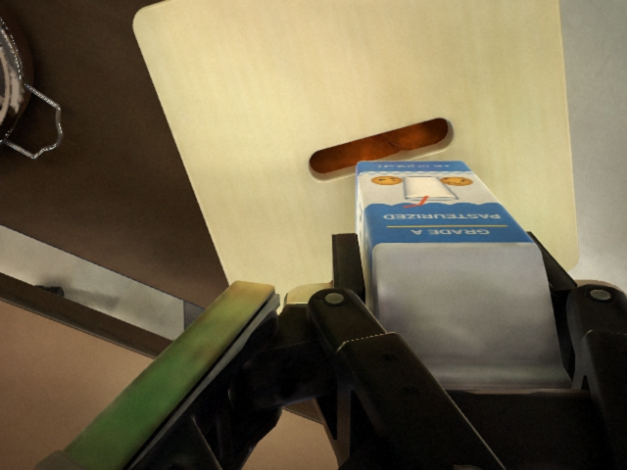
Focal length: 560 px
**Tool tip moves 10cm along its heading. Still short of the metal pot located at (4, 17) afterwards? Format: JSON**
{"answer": true}

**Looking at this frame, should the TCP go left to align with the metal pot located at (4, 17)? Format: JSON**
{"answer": true}

